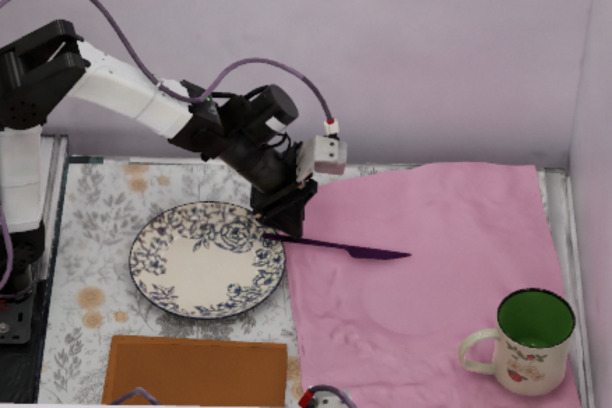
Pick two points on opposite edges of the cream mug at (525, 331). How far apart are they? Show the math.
True span ≈ 13.8 cm
Opposite edges: (500, 382), (546, 289)
Span in the image = sqrt((546 - 500)^2 + (382 - 289)^2) = 104 px
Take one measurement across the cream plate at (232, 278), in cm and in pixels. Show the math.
True span ≈ 21.8 cm
Opposite edges: (128, 260), (286, 260)
Span in the image = 286 - 128 = 158 px
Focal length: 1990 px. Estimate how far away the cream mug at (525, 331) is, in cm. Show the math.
Depth = focal length * true span / span in the image = 1990 * 13.8 / 104 = 264.1 cm
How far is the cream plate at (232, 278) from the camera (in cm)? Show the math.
Depth = focal length * true span / span in the image = 1990 * 21.8 / 158 = 274.6 cm
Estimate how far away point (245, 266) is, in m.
2.773
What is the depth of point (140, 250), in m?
2.774
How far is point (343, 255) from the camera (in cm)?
279.4
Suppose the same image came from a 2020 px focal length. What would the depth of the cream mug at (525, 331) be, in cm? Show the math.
Depth = focal length * true span / span in the image = 2020 * 13.8 / 104 = 268.0 cm
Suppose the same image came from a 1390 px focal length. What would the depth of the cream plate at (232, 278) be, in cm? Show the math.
Depth = focal length * true span / span in the image = 1390 * 21.8 / 158 = 191.8 cm
